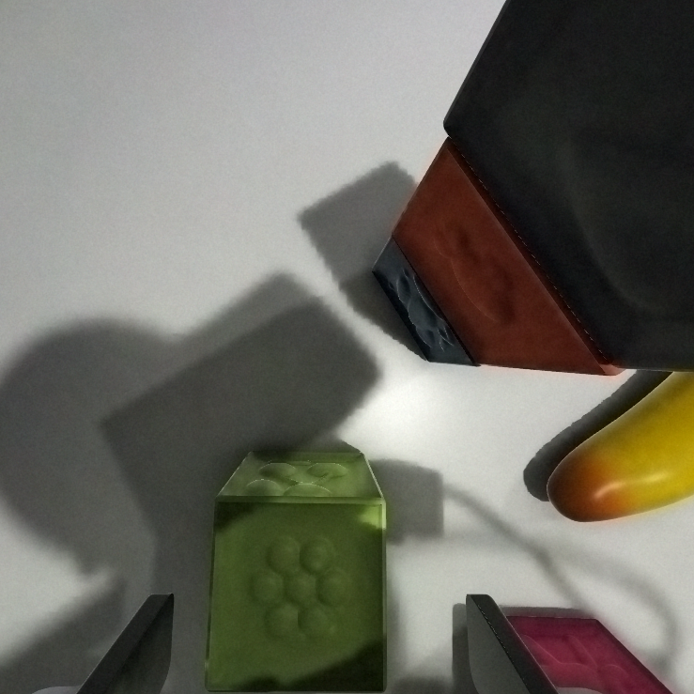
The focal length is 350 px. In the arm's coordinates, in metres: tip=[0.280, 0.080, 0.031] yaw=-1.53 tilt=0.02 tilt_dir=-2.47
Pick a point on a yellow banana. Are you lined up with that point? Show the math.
Yellow banana: pixel (608, 483)
Spot straight below the gripper: (321, 536)
Gap right in the picture ≈ 0.112 m
Gap up in the picture ≈ 0.029 m
Picture right, in the arm's axes = (cos(yaw), sin(yaw)) = (cos(-1.53), sin(-1.53)) = (0.041, -0.999)
Picture up, in the arm's axes = (-sin(yaw), cos(yaw)) = (0.999, 0.041)
Move = gap right × picture right + gap up × picture up = 0.112 × (0.041, -0.999) + 0.029 × (0.999, 0.041) = (0.034, -0.111) m
Goal = tip + move = (0.280, 0.080) + (0.034, -0.111) = (0.314, -0.031) m
Length of the move = √(0.034² + (-0.111)²) = 0.116 m
Lined up (within 0.02 m)? 0.116 ≥ 0.02, so no
